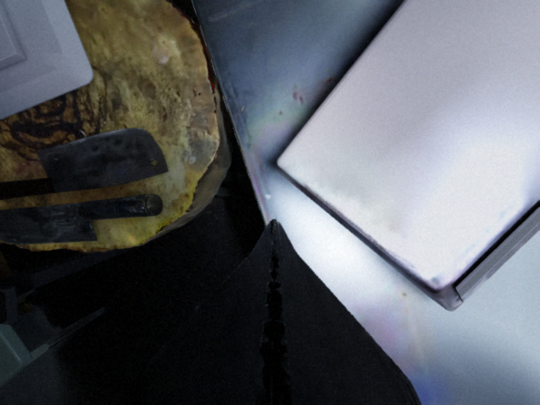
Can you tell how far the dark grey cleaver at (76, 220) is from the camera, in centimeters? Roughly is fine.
It's roughly 32 centimeters from the lens.
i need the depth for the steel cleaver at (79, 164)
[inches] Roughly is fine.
I'd say 12 inches.
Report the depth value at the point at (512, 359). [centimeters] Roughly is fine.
It's about 31 centimeters away.
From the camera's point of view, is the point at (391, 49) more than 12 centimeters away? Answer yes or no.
yes
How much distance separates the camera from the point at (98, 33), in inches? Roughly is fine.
The camera is 12 inches from the point at (98, 33).
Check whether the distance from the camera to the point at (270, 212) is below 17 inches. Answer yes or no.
yes
